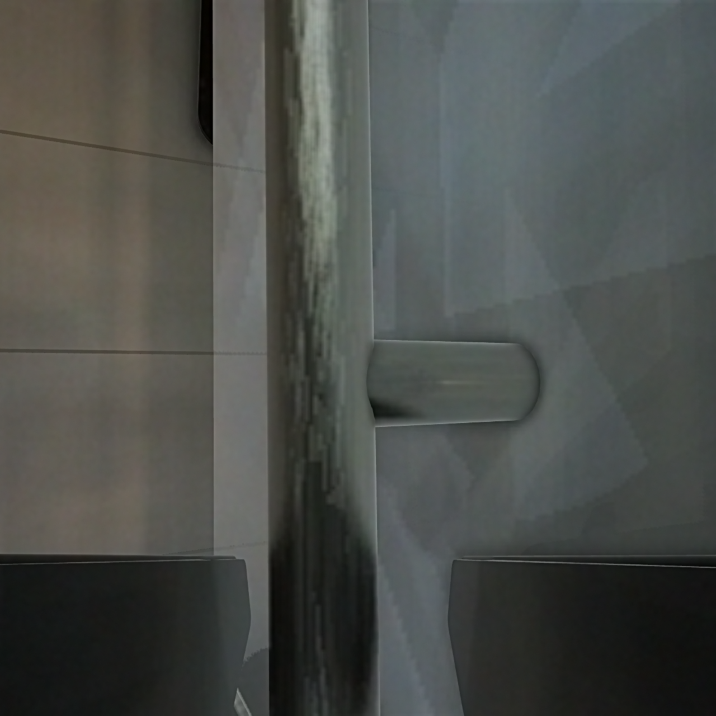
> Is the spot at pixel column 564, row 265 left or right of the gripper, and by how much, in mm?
26 right
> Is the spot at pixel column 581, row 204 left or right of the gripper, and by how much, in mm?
27 right
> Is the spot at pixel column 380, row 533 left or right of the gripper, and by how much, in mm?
6 right
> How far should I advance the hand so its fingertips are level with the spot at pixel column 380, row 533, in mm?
28
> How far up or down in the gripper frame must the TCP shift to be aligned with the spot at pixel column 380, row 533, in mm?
14 down
